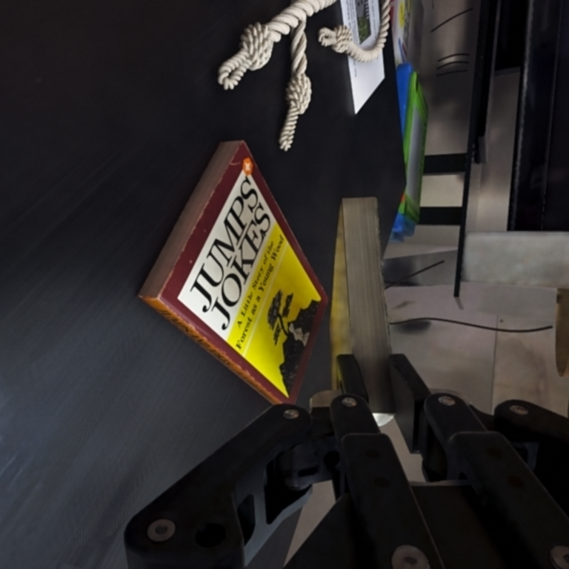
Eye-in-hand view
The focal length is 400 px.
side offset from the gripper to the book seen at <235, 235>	left 6.5cm
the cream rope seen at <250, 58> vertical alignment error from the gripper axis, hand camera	up 15.0cm
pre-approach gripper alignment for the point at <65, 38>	left 11.7cm and up 13.0cm
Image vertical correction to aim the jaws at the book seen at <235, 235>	up
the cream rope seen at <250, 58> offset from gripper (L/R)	left 5.7cm
